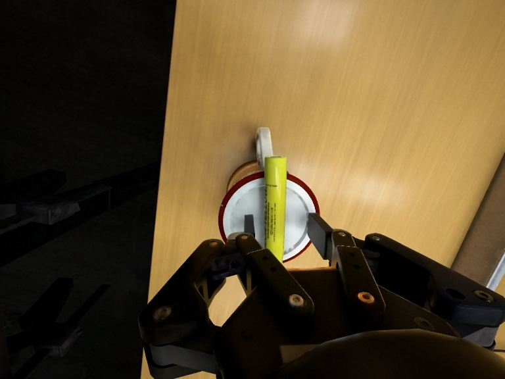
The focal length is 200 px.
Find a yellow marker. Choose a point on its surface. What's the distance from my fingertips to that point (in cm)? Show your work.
Where the fingertips would meet: pixel (280, 222), depth ≈ 17.3 cm
Yellow marker: pixel (277, 231), depth ≈ 15.9 cm
Forward = object depth - fingertip depth = 15.9 - 17.3 = -1.4 cm
Right of the fingertips ≈ -0.3 cm
Down from the fingertips ≈ 0.5 cm
Straight-line distance = √(forward² + right² + down²) = √((-1.4)² + (-0.3)² + 0.5²) = 1.5 cm
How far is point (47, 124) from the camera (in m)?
0.903
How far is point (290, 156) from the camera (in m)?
0.254
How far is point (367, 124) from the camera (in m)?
0.248
